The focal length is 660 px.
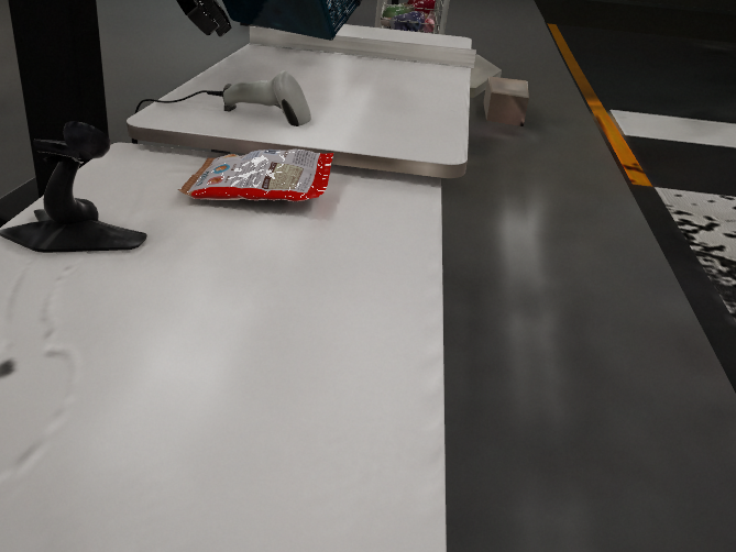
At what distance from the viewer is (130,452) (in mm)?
554

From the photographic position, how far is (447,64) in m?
1.747

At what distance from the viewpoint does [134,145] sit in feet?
3.867

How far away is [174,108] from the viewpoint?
4.078 ft

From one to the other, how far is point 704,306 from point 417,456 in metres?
2.007

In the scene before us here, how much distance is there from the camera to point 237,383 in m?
0.641

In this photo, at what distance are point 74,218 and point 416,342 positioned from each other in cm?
46.5

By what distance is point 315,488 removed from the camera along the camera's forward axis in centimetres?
53.5

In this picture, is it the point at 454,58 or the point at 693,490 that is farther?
the point at 454,58

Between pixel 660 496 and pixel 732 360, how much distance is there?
2.286ft

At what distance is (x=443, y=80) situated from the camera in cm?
159.5

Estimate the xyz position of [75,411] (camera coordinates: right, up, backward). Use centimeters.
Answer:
(-26.2, -12.2, -59.1)

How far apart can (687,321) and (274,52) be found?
1.544 m

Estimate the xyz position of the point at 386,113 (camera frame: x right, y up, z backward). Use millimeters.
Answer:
(37, 324, -1318)

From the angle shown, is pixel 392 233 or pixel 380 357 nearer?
pixel 380 357

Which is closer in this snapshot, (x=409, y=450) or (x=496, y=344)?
(x=409, y=450)

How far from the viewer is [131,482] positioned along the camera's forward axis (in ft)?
1.729
